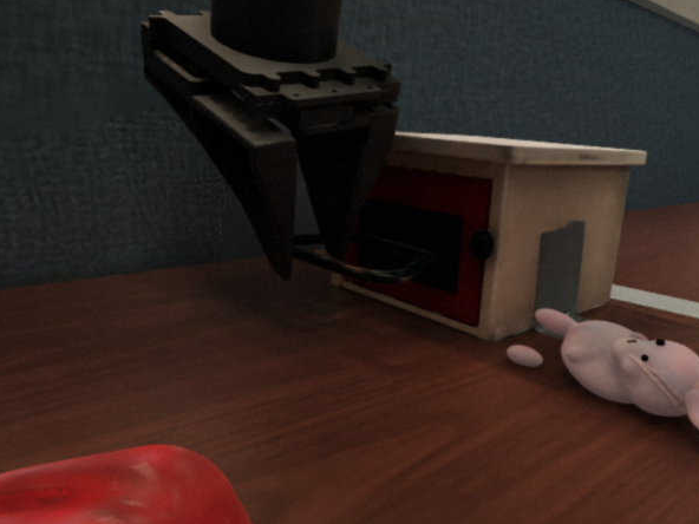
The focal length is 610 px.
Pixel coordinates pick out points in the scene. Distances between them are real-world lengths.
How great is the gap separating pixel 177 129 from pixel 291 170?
0.618 feet

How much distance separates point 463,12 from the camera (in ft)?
1.94

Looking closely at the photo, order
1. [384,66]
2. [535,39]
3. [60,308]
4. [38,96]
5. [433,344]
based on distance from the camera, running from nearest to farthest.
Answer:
[384,66], [433,344], [60,308], [38,96], [535,39]

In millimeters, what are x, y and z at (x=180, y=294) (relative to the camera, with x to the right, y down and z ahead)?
(-101, 20, 388)

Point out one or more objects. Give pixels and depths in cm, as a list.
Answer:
- pink rabbit (613, 369): 25.1 cm
- beige box (551, 214): 33.2 cm

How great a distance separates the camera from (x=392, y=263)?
37.2 cm

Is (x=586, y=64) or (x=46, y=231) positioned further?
(x=586, y=64)

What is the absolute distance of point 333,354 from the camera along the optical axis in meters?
0.30

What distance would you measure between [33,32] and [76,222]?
0.11 meters

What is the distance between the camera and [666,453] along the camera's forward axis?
0.686 feet

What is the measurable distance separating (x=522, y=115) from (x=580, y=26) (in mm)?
152

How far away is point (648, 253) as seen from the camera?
58.8cm

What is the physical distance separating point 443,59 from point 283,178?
36.7 cm

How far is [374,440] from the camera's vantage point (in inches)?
8.57

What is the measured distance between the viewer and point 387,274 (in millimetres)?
291

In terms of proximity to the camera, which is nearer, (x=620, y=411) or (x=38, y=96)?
(x=620, y=411)

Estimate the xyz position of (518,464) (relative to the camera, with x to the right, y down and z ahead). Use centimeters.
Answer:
(5.9, 7.0, 20.2)

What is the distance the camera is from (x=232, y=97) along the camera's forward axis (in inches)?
11.56
